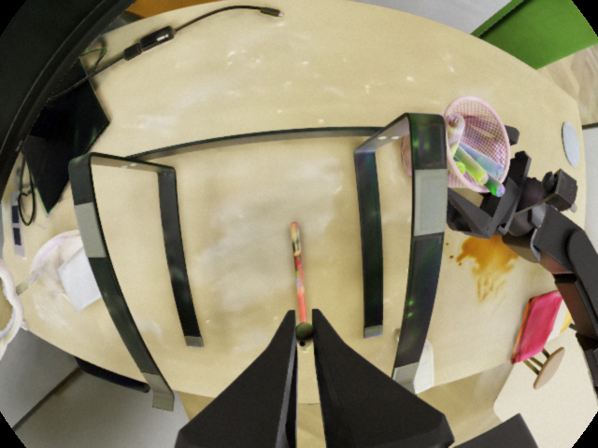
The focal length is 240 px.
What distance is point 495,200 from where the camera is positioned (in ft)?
0.617

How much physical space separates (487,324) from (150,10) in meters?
1.203

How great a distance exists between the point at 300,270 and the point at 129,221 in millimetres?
229

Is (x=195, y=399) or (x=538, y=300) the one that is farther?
(x=195, y=399)

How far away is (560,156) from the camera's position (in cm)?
26.6

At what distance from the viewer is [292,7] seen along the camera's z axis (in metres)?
0.235

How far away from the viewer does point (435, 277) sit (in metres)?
0.149

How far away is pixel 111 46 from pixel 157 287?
385 millimetres

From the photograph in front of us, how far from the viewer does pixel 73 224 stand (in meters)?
0.261

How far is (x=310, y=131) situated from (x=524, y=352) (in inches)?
22.93

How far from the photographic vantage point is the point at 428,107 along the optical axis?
256mm

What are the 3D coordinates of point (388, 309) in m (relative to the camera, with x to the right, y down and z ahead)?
(0.114, 0.110, 0.285)

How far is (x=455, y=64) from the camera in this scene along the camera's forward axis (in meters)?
0.248

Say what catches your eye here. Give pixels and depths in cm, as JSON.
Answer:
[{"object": "black laptop stand", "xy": [423, 192], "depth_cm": 13.1}, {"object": "pink cloth", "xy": [528, 339], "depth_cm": 29.8}, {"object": "black cable", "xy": [156, 36], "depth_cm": 22.1}]

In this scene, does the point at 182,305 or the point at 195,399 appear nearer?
the point at 182,305

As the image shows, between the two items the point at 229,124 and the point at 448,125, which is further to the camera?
the point at 229,124

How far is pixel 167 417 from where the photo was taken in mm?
916

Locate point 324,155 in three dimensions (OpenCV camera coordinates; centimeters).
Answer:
(2.8, -7.6, 26.1)
